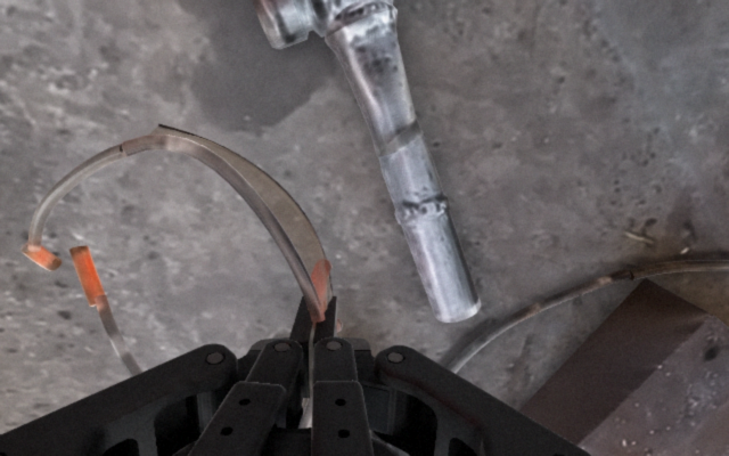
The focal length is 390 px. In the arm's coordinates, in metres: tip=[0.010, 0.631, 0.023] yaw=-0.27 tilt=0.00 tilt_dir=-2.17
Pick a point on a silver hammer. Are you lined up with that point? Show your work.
Silver hammer: at (365, 51)
Where the gripper would land: (334, 243)
Offset right in the image ≈ 0.017 m
Offset up in the image ≈ 0.117 m
Image right, in the arm's axes = (cos(yaw), sin(yaw)) = (cos(-0.27), sin(-0.27)) = (0.964, -0.267)
Image up, in the arm's axes = (-sin(yaw), cos(yaw)) = (0.267, 0.964)
Move = offset right × image right + offset up × image up = 0.017 × (0.964, -0.267) + 0.117 × (0.267, 0.964) = (0.048, 0.108) m
Target = tip + move = (0.010, 0.631) + (0.048, 0.108) = (0.058, 0.739) m
Distance to move = √(0.048² + 0.108²) = 0.118 m
Lined up (within 0.02 m)? 0.118 ≥ 0.02, so no
